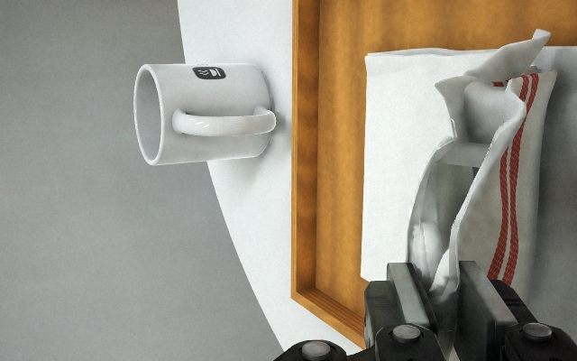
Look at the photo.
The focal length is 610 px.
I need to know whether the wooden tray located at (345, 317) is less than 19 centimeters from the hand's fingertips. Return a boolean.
False
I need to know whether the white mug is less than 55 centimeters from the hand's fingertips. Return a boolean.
True
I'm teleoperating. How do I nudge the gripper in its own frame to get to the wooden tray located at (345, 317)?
Left: 0.7 centimeters, down: 12.3 centimeters, forward: 21.8 centimeters
